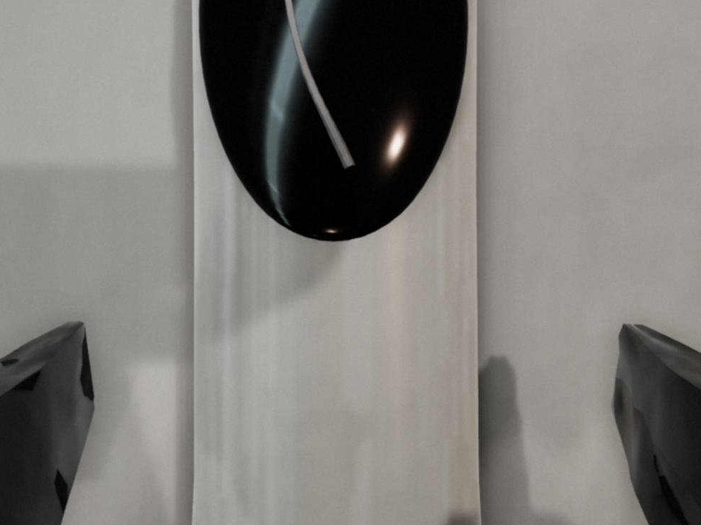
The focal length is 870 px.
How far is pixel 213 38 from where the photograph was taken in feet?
0.380

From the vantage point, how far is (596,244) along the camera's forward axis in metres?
0.139

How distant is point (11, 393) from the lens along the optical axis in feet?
0.276

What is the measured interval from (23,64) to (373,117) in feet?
0.211

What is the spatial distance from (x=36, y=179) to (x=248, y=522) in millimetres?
65

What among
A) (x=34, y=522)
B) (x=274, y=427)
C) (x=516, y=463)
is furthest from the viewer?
(x=516, y=463)

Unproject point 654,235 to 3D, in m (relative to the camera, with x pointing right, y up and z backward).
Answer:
(0.049, 0.004, -0.139)

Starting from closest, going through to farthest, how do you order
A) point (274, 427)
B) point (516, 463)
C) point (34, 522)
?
1. point (34, 522)
2. point (274, 427)
3. point (516, 463)

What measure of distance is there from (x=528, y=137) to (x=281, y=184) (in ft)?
0.159

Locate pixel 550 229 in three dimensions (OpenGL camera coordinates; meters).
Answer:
(0.032, 0.005, -0.139)

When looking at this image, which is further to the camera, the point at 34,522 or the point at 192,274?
the point at 192,274

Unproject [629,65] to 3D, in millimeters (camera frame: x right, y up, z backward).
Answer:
(46, 33, -143)

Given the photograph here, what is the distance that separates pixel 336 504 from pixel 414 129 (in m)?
0.049

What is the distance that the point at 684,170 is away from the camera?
141 mm

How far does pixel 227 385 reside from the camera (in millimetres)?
113

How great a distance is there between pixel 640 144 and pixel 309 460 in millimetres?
75

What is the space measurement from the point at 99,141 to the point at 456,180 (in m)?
0.059

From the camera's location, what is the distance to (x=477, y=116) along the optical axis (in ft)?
0.464

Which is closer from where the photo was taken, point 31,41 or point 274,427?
point 274,427

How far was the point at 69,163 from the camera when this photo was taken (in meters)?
0.139

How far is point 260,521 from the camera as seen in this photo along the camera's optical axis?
0.110m

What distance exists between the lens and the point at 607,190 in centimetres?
14.0
